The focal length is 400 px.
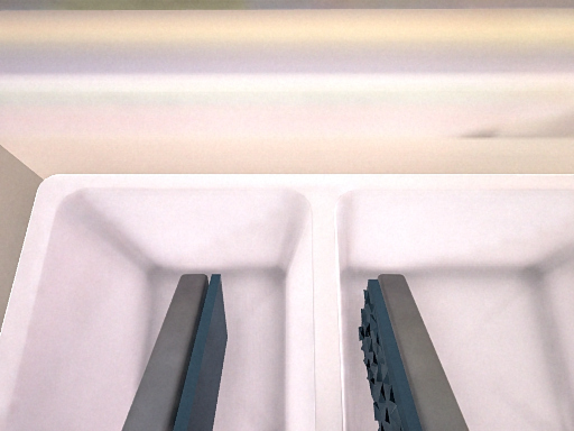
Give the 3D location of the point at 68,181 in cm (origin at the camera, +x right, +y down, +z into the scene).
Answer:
(-4.7, -0.7, 8.7)

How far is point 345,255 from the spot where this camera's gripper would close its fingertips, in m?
0.028

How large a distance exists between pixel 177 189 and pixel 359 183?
3.9cm

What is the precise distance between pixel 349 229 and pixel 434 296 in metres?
0.041

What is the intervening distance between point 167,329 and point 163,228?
0.034 meters

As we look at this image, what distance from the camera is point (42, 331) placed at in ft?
0.259

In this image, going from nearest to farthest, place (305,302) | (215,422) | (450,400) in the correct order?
(450,400) → (305,302) → (215,422)

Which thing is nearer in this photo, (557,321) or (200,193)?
(200,193)

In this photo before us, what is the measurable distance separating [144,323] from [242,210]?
51mm

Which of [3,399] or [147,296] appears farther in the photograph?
[147,296]

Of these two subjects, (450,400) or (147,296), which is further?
(147,296)

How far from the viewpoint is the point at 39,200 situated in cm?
8.5

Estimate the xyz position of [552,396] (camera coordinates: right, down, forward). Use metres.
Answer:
(0.073, 0.050, 0.111)

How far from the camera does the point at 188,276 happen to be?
88 millimetres

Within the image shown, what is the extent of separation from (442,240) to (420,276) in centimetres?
2.0

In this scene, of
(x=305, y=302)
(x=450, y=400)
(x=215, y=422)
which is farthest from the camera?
(x=215, y=422)

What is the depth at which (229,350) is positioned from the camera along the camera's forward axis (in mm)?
116

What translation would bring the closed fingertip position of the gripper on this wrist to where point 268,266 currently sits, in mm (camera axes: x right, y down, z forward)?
(-7, -6, 29)

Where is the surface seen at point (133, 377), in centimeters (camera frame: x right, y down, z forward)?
(-4.3, 4.5, 11.2)

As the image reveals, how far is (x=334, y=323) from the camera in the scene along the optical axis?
0.075 m

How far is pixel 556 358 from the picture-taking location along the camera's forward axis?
0.371 ft

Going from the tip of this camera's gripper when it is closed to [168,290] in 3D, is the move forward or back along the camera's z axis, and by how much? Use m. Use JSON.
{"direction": "forward", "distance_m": 0.029}

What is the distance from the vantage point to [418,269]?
12.3 cm

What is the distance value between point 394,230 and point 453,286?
35mm

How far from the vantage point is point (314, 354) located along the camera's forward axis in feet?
0.242

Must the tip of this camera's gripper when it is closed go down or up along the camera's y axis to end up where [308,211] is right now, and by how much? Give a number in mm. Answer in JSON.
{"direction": "up", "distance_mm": 22}

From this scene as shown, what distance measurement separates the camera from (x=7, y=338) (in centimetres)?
7.5
